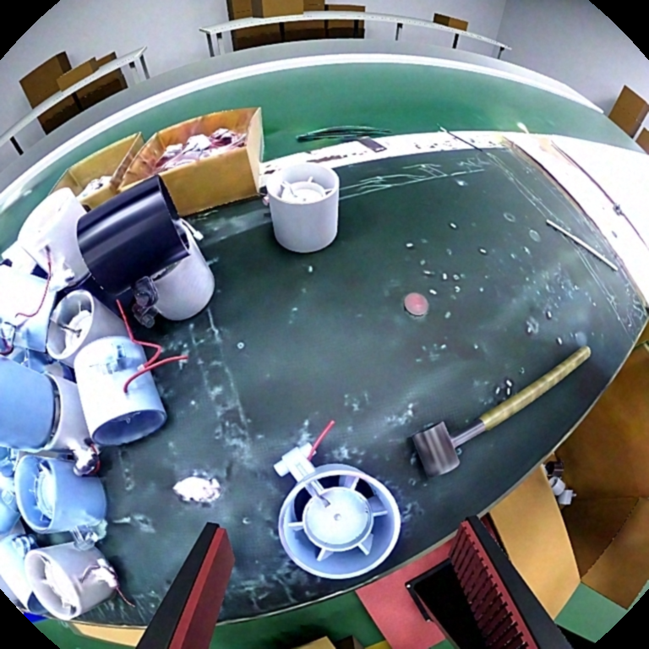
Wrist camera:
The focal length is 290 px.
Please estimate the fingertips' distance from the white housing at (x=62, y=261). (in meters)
The distance from the fingertips to the white housing at (x=62, y=261) is 0.236 m.
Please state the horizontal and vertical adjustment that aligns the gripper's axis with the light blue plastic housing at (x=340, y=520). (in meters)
In the gripper frame, pointing the fingers straight at the light blue plastic housing at (x=340, y=520) calls for a shift of 0.001 m right and 0.023 m down.
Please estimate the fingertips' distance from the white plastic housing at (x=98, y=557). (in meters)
The distance from the fingertips to the white plastic housing at (x=98, y=557) is 0.205 m.
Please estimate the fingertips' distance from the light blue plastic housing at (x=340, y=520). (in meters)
The distance from the fingertips to the light blue plastic housing at (x=340, y=520) is 0.034 m.
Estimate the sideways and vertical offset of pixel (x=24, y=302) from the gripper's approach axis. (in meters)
In the gripper frame, pointing the fingers straight at pixel (x=24, y=302) calls for a shift of 0.215 m left and 0.094 m up.
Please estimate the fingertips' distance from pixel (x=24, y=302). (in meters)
The distance from the fingertips to pixel (x=24, y=302) is 0.237 m.
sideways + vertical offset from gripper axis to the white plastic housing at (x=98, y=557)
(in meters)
The sideways and vertical offset from the gripper's axis to the white plastic housing at (x=98, y=557) is 0.180 m left and 0.097 m down.
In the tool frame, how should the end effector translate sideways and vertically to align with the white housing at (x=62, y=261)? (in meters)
The sideways and vertical offset from the gripper's axis to the white housing at (x=62, y=261) is 0.194 m left and 0.120 m up.
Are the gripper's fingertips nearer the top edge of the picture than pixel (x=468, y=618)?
Yes.
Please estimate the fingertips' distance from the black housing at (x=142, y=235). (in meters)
The distance from the fingertips to the black housing at (x=142, y=235) is 0.166 m.
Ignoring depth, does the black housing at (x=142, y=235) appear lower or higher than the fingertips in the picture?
The black housing at (x=142, y=235) is higher in the picture.
